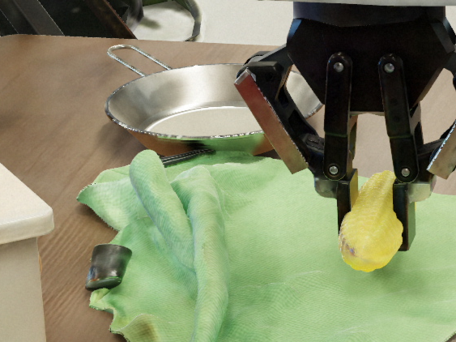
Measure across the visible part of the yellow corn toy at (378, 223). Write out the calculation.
Real span ≈ 2.9 cm
Endpoints: (351, 208), (401, 236)
Apparent span = √((401 - 351)² + (236 - 208)²) = 57 px
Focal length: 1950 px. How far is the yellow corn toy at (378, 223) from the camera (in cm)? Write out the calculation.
Distance from the camera = focal length · real span / apparent span = 1950 · 2.9 / 57 = 99.2 cm
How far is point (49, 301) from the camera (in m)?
1.01
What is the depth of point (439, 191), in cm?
112.1
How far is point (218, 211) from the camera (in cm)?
102.2
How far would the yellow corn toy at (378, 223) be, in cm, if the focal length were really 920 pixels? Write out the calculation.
Distance from the camera = focal length · real span / apparent span = 920 · 2.9 / 57 = 46.8 cm
